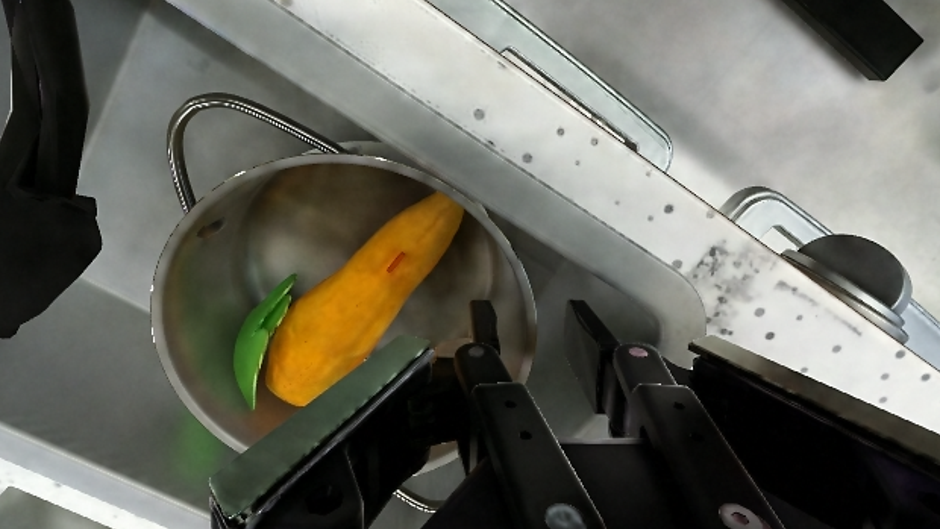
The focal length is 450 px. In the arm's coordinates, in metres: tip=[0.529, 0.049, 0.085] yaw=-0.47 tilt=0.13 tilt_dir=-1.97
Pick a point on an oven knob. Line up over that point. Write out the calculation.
Oven knob: at (871, 284)
Where the gripper would land: (508, 264)
Error right in the picture ≈ 0.150 m
Error up in the picture ≈ 0.002 m
Picture right, in the arm's axes = (cos(yaw), sin(yaw)) = (cos(-0.47), sin(-0.47)) = (0.892, -0.453)
Picture up, in the arm's axes = (-sin(yaw), cos(yaw)) = (0.453, 0.892)
Move = error right × picture right + error up × picture up = 0.150 × (0.892, -0.453) + 0.002 × (0.453, 0.892) = (0.135, -0.066) m
Target = tip + move = (0.529, 0.049) + (0.135, -0.066) = (0.664, -0.017) m
Distance to move = √(0.135² + (-0.066)²) = 0.150 m
Already lined up (within 0.02 m)? 0.150 ≥ 0.02, so no
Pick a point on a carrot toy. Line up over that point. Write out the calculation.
Carrot toy: at (344, 305)
Where the gripper would land: (508, 264)
Error right in the picture ≈ -0.069 m
Error up in the picture ≈ 0.001 m
Picture right, in the arm's axes = (cos(yaw), sin(yaw)) = (cos(-0.47), sin(-0.47)) = (0.892, -0.453)
Picture up, in the arm's axes = (-sin(yaw), cos(yaw)) = (0.453, 0.892)
Move = error right × picture right + error up × picture up = -0.069 × (0.892, -0.453) + 0.001 × (0.453, 0.892) = (-0.061, 0.032) m
Target = tip + move = (0.529, 0.049) + (-0.061, 0.032) = (0.468, 0.081) m
Distance to move = √((-0.061)² + 0.032²) = 0.069 m
Already lined up (within 0.02 m)? 0.069 ≥ 0.02, so no
